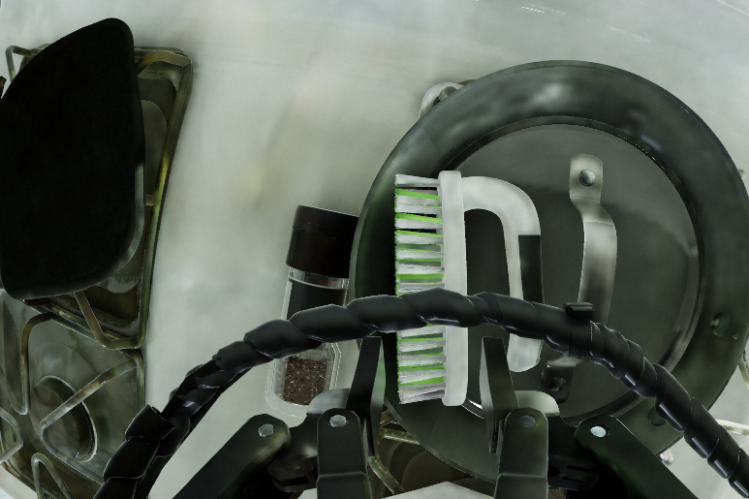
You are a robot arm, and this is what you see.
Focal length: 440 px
Q: By how much, and which way, is the grate at (102,336) off to the side of the gripper? A rough figure will do.
A: left: 0.23m
Q: how far to the white scrubbing brush at (488,192) from gripper tips in each direction
A rough figure will do.
A: right: 0.02m / up: 0.04m / forward: 0.05m
Q: Which of pixel (303,103) and pixel (47,196) is closer to the fingertips of the robot arm?
A: pixel (303,103)
Q: Pixel (37,213): nearer than 0.57m to the end effector's fingertips?
A: yes
Q: How far away along the pointing direction is the grate at (102,336) from the gripper fingertips? A rough figure will do.
A: 0.06m
